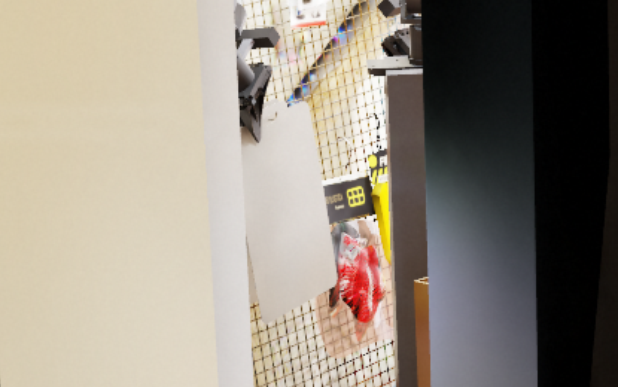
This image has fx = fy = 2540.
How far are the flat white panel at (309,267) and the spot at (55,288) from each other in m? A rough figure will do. 1.4 m
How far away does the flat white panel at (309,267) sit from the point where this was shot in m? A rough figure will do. 4.5 m
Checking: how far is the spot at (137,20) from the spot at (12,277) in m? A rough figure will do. 0.4 m
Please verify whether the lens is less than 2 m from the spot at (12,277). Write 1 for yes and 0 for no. 0
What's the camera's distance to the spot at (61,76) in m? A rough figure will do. 3.1 m
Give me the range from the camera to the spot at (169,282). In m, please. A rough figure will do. 3.3 m
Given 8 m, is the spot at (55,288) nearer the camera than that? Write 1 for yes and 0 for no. 1
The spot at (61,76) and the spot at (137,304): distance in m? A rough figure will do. 0.3 m
